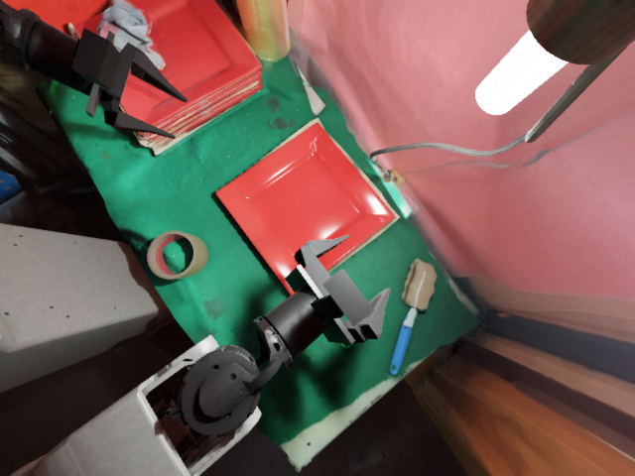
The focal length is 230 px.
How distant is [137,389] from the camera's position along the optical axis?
198mm

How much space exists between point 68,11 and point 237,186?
0.461 meters

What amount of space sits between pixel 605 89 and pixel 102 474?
49.9 cm

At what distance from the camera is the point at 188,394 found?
0.191 meters

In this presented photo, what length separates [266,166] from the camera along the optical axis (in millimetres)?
469

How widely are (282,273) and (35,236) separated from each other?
0.371 metres

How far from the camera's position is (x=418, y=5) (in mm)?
280

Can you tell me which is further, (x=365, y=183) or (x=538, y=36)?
(x=365, y=183)

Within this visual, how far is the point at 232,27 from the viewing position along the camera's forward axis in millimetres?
461

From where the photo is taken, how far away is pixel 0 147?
107.2 cm

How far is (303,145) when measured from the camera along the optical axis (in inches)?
18.88

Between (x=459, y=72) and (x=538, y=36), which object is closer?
(x=538, y=36)

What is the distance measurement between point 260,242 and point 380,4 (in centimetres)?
41.1

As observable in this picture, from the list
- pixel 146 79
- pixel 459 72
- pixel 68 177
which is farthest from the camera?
pixel 68 177

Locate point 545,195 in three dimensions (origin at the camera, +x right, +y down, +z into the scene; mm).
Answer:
(262, -49, 268)

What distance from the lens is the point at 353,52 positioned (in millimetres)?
432

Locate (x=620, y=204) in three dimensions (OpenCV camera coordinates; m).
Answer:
(0.281, -0.031, 0.215)
